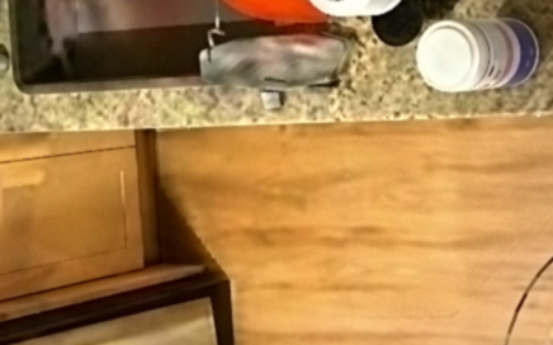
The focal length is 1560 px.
Measured from the camera, pixel (506, 296) is 3.44 meters away.
Pixel (439, 80) appears at a camera distance of 2.29 meters.
Of pixel (357, 168) and pixel (387, 64), the shallower in depth is pixel (387, 64).
The depth of pixel (491, 274) minus the depth of pixel (419, 104) comes out to 0.90 meters.
Pixel (398, 159) is at a depth of 3.57 meters.
The direct distance between pixel (439, 80) and pixel (506, 296) works out to 1.26 meters.
